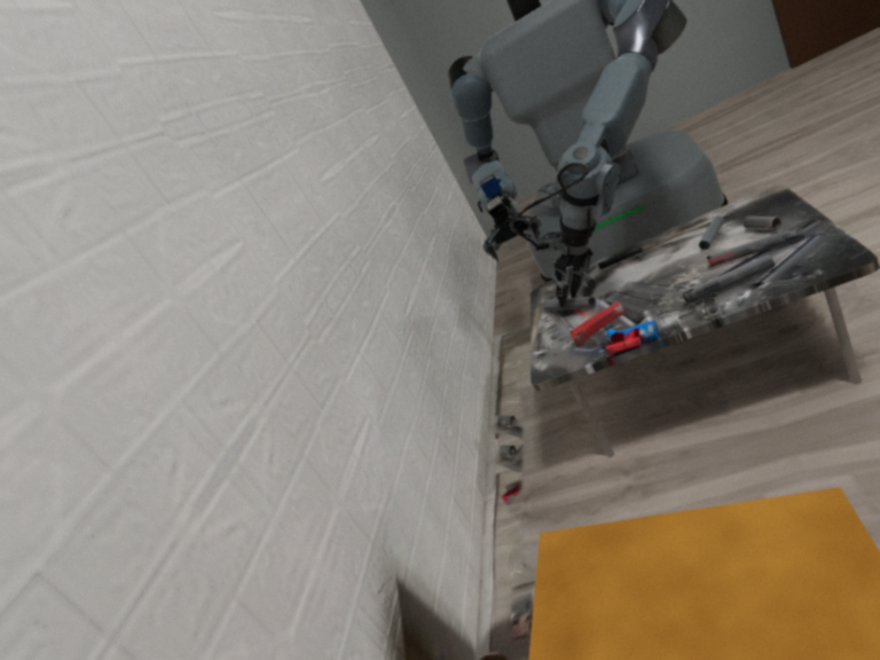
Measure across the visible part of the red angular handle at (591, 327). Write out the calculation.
Actual span ≈ 11.7 cm
Opposite edges: (573, 340), (622, 307)
Apparent span = √((622 − 573)² + (340 − 307)²) = 59 px
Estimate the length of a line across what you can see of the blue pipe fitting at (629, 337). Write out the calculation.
Actual span ≈ 8.2 cm
Opposite edges: (609, 341), (658, 332)
Apparent span = √((658 − 609)² + (341 − 332)²) = 50 px
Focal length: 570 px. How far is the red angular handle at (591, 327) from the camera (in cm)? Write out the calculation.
Distance = focal length × actual span / apparent span = 570 × 11.7 / 59 = 113.0 cm
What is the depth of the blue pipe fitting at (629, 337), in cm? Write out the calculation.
Distance = focal length × actual span / apparent span = 570 × 8.2 / 50 = 93.5 cm
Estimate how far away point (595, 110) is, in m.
1.018
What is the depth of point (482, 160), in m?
1.819
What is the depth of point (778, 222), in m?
1.075
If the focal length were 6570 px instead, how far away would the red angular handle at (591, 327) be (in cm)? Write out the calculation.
Distance = focal length × actual span / apparent span = 6570 × 11.7 / 59 = 1302.9 cm
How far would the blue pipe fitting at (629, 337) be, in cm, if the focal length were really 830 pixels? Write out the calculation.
Distance = focal length × actual span / apparent span = 830 × 8.2 / 50 = 136.1 cm
